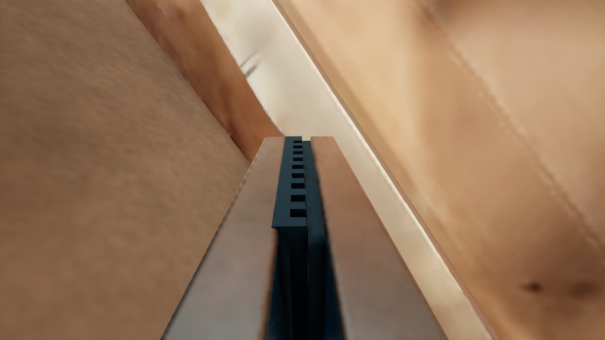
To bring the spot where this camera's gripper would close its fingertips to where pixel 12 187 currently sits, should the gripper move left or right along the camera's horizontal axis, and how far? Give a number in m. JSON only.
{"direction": "left", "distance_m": 0.115}

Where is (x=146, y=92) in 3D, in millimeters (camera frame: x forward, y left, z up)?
(220, 121, 60)

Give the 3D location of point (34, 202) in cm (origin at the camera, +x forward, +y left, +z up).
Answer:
(11.5, 10.8, -1.3)

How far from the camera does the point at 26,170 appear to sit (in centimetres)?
12.1

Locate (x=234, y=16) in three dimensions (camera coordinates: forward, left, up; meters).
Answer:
(0.222, 0.053, 0.120)

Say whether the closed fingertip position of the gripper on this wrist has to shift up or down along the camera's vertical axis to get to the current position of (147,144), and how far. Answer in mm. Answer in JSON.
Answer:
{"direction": "up", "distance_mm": 19}

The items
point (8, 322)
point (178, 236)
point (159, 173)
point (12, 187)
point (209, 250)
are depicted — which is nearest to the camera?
point (209, 250)

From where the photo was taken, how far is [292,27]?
8.44 inches

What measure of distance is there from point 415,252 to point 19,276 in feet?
0.601

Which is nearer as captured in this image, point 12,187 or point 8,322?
point 8,322

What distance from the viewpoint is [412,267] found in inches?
6.90

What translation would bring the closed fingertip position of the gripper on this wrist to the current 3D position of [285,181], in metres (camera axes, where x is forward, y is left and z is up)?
(-0.030, 0.002, 0.001)

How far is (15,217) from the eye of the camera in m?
0.107

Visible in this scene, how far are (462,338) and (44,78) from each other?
0.283 m

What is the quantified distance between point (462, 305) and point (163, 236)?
0.170m

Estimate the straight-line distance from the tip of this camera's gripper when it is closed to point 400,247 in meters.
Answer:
0.129

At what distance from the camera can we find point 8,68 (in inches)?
5.92

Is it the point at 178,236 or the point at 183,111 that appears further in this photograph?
the point at 183,111

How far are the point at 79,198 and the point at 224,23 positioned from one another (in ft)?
0.548

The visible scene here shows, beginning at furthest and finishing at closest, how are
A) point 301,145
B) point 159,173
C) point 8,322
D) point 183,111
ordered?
point 183,111
point 159,173
point 8,322
point 301,145

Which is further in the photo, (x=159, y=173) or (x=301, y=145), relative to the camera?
(x=159, y=173)

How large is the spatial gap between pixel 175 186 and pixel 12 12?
0.506ft

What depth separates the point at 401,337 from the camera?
0.020m

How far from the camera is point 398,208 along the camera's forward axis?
0.177 meters

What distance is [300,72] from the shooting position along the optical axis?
0.656 feet

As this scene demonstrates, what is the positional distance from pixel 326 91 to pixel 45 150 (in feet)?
0.508

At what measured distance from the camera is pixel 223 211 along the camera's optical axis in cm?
18.6
